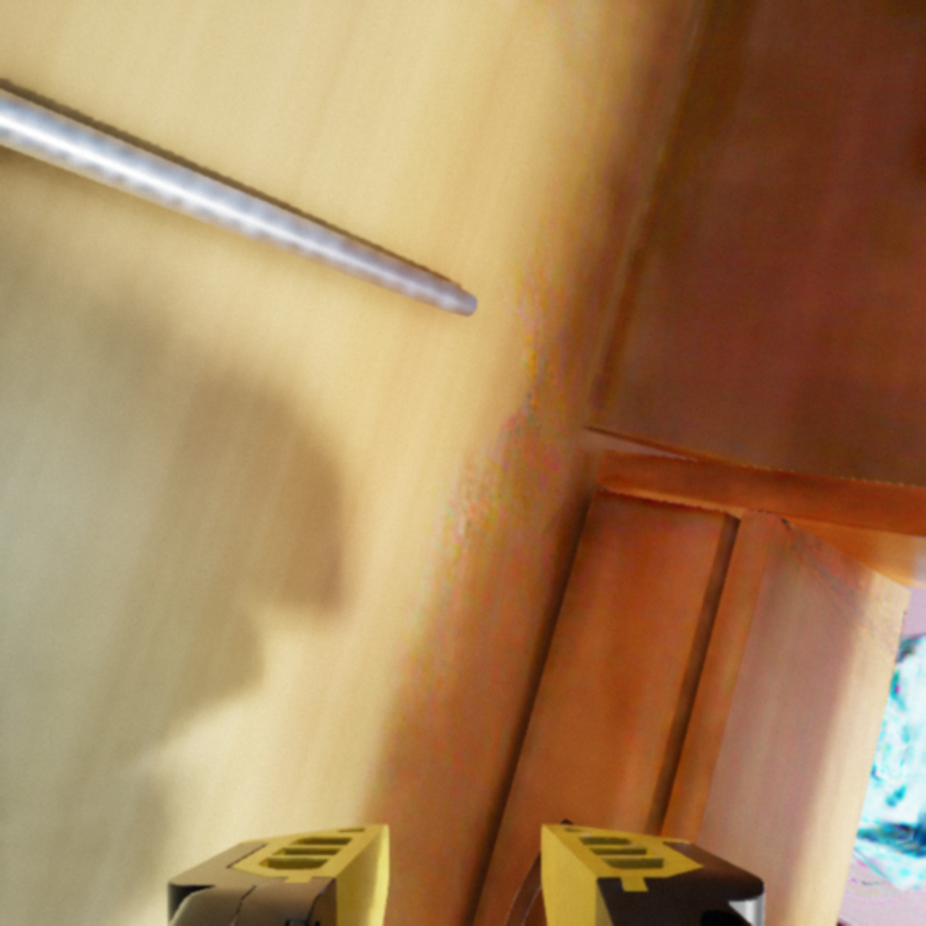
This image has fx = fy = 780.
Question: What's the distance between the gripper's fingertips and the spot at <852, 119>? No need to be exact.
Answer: 11 in.

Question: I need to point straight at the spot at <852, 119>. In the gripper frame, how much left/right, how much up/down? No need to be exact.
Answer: Right by 6 in / up by 8 in.

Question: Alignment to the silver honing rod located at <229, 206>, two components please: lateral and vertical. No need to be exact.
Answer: Left by 2 in / up by 6 in.

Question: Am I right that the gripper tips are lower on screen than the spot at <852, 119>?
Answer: Yes.

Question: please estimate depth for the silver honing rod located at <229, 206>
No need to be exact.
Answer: 7 in.

